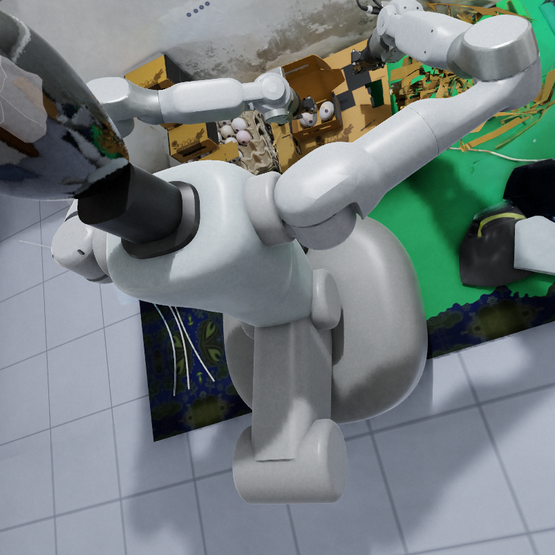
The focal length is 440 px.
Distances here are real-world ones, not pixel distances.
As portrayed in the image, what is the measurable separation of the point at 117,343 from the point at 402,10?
1.460m

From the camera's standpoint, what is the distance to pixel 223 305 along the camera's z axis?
2.541 ft

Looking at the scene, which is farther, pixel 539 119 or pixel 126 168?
pixel 539 119

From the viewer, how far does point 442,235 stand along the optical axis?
128.4 centimetres

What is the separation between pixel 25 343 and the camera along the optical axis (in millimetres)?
1944

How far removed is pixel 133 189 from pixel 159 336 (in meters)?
1.175

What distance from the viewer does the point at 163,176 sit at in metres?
0.675

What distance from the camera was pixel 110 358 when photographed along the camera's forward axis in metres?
1.733

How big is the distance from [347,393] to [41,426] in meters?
1.350

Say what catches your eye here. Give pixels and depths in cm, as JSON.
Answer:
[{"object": "light grey block", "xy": [542, 237], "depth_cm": 111.5}]

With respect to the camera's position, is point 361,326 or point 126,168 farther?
point 361,326

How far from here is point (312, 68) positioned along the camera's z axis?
1205 mm

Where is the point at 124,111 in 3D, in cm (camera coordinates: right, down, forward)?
(-31.9, -34.9, 92.6)

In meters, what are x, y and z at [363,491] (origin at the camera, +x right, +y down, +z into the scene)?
(0.242, 0.592, 1.250)

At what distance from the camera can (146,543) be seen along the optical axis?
4.946ft

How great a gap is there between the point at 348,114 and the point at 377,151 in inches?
30.95

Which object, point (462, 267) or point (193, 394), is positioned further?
point (193, 394)

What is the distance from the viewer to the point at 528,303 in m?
1.153
